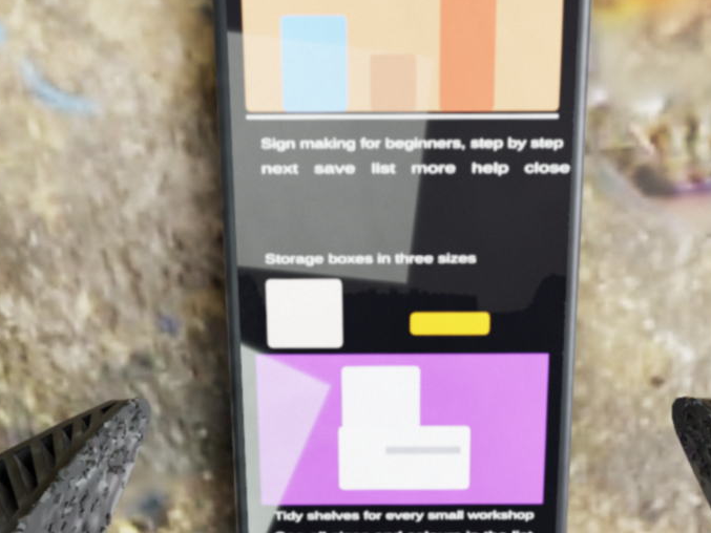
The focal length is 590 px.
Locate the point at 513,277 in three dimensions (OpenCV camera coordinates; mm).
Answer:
(36, 2, 133)

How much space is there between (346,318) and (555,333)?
0.048m

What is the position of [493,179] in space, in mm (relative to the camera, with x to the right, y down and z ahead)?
(31, -19, 128)

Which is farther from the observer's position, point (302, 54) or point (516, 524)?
point (516, 524)

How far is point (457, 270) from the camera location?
0.437 feet

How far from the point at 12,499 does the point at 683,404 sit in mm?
108

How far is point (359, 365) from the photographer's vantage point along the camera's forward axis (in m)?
0.140

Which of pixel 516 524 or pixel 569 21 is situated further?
pixel 516 524

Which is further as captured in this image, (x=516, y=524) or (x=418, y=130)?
(x=516, y=524)

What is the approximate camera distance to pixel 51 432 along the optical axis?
0.312 ft

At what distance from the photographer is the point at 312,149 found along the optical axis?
5.06 inches

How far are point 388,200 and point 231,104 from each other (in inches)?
1.58

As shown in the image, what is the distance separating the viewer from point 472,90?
12.4 cm

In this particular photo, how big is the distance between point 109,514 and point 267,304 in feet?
0.169

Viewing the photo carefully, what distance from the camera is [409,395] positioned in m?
0.141

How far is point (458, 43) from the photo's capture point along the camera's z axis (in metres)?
0.121

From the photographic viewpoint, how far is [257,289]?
0.137 metres
